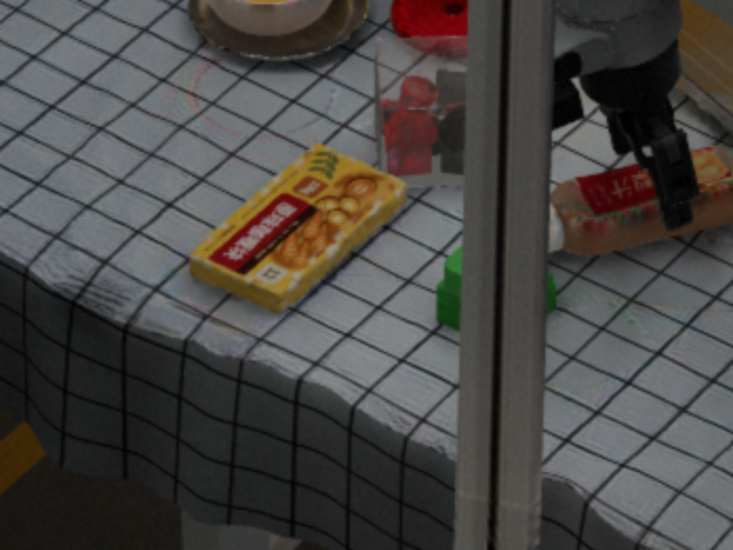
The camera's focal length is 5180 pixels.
Estimate the camera's range to the bowl at (230, 9). Report lengths in feet. -> 13.0
distance camera pixel (199, 380)
Report lengths in feet. -> 12.3
What is the distance between the camera and pixel (342, 180)? Report lengths in feet. -> 12.6
Length of the straight line joining pixel (710, 466) and the bowl at (230, 9)? Report lengths in feet. -> 1.9
Checking: how far is pixel (710, 466) from my camera right now? Report lengths in feet. -> 11.9
